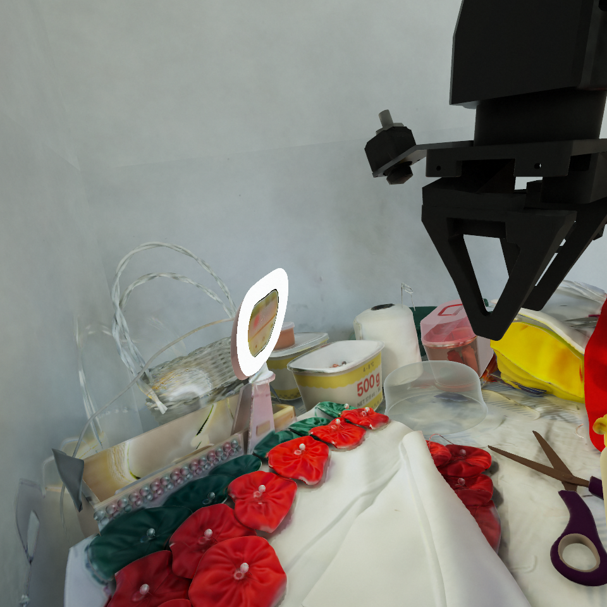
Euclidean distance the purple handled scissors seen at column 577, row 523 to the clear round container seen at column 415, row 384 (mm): 221
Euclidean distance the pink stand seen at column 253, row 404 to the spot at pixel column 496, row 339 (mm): 253
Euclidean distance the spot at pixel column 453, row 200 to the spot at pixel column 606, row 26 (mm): 85
